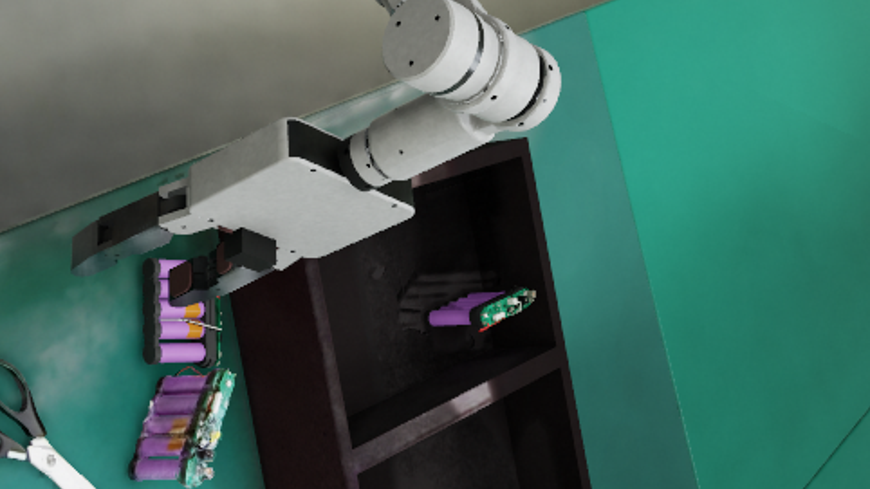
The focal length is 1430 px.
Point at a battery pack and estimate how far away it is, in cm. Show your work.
Pixel: (481, 304)
Endpoints: (424, 319), (530, 303)
Size in pixels = √((530 - 424)² + (319 - 303)²) = 107 px
Actual size ≈ 13.1 cm
Distance = focal length · actual size / size in pixels = 1430 · 13.1 / 107 = 175.1 cm
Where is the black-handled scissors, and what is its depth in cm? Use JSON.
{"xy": [76, 482], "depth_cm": 134.1}
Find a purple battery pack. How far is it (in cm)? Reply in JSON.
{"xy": [203, 406], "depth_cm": 137.0}
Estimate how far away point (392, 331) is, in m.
1.699
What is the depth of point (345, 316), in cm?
163.8
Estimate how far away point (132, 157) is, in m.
2.473
